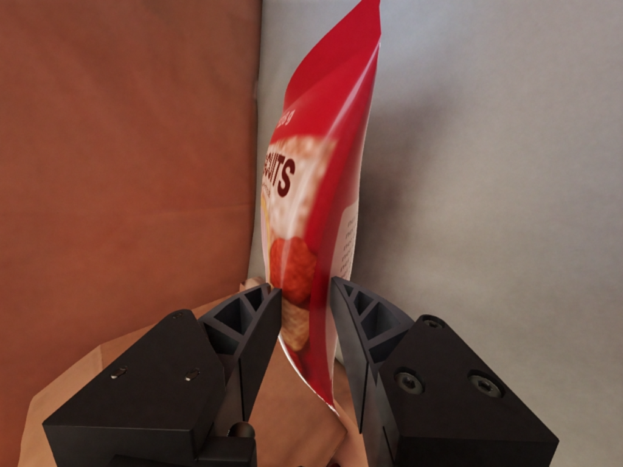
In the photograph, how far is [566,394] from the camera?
4.18 inches

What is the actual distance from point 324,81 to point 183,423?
4.91 inches

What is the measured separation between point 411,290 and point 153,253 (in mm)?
276

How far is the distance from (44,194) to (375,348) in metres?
0.272

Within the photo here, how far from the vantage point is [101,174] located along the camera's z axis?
0.182 meters

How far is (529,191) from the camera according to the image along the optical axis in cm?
10.4

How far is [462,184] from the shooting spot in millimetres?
123

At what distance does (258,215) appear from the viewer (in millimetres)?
288

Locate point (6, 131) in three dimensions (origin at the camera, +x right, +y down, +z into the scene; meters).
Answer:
(-0.218, -0.073, 0.143)

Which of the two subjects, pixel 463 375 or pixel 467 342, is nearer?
pixel 463 375

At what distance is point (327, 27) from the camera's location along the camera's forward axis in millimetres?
169

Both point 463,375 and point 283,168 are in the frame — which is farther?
point 283,168

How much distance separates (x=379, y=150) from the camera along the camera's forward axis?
155 millimetres

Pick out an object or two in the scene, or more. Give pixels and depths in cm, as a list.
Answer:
- red snack bag [329,154]: 8.4 cm

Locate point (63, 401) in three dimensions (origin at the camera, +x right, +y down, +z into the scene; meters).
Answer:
(-0.204, 0.138, 0.165)

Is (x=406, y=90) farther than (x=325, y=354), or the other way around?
(x=406, y=90)

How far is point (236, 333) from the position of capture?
0.208ft

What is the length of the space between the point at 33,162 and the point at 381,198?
10.78 inches
